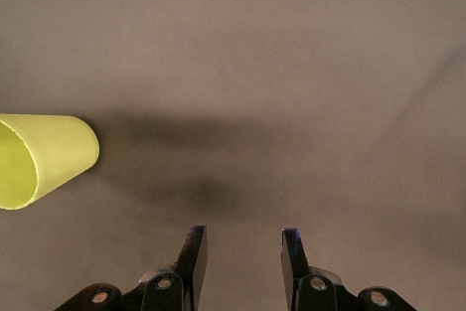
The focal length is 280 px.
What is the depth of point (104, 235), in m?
0.329
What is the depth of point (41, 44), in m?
0.266
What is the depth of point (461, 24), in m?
0.206
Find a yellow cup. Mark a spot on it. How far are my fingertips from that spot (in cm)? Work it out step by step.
Where the fingertips would meet: pixel (247, 247), depth ~ 14.1 cm
Yellow cup: pixel (62, 151), depth ~ 23.5 cm
Forward = object depth - fingertip depth = 23.5 - 14.1 = 9.4 cm
Right of the fingertips ~ -15.7 cm
Down from the fingertips ~ -5.8 cm
Straight-line distance = sqrt(forward**2 + right**2 + down**2) = sqrt(9.4**2 + (-15.7)**2 + (-5.8)**2) = 19.2 cm
